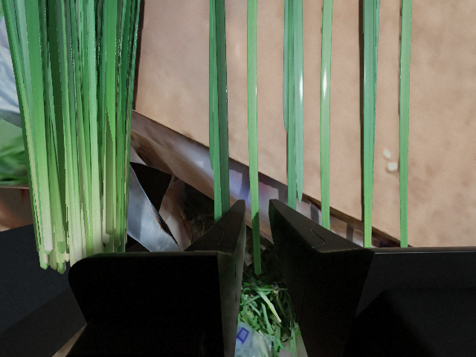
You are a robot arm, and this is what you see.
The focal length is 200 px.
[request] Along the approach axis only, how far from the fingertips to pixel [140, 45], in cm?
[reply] 4.0 centimeters.
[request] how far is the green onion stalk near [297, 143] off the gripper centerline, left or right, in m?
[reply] 0.024 meters to the right.
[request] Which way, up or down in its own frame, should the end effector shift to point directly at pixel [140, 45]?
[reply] Up.
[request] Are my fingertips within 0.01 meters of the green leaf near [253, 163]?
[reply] No.
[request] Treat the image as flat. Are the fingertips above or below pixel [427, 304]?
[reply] Above.
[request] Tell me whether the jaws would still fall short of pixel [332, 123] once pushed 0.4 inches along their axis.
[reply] Yes.
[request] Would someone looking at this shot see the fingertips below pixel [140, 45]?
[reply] Yes.
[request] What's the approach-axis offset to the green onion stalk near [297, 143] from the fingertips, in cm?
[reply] 1.6 centimeters.
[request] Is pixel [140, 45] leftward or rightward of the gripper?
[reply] Left.
